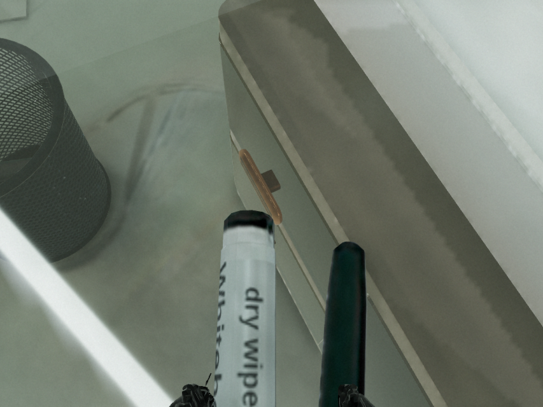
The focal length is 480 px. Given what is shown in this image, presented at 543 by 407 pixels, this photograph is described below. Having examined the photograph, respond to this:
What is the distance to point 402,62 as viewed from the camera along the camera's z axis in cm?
7.3

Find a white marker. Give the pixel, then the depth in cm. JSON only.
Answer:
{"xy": [253, 234], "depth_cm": 11.8}

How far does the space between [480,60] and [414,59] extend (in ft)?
0.066

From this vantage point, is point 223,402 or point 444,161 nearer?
point 444,161

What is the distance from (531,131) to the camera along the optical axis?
0.253 ft

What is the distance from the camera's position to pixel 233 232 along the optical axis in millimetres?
119

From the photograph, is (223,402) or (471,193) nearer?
(471,193)

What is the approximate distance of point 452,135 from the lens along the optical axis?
6.9 centimetres

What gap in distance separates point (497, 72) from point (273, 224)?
6.3 centimetres

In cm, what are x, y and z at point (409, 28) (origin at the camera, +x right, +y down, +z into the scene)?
(1.9, -2.5, 6.8)

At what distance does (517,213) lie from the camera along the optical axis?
0.063 m

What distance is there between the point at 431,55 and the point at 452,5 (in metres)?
0.029

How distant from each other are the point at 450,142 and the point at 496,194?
0.033ft

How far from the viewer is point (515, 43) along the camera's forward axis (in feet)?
0.275

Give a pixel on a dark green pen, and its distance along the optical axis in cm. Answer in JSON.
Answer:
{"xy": [347, 337], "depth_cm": 11.1}

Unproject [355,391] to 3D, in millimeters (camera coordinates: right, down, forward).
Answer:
(15, 32, 83)

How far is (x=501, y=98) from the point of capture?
7.9 cm

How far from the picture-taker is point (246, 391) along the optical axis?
10.3 cm
